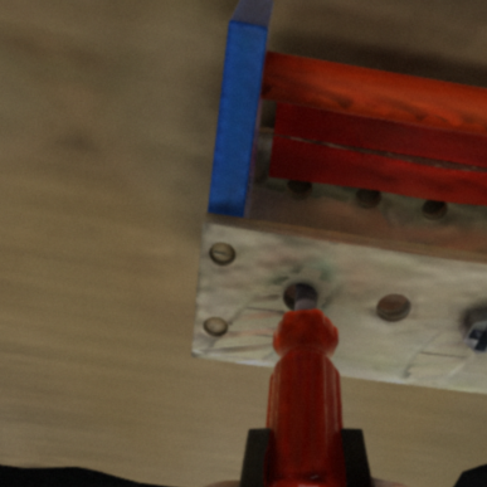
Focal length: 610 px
Lining the jaws up with the grey toy bolt requires a translation of 7.2 centimetres to the right and 1.9 centimetres up.
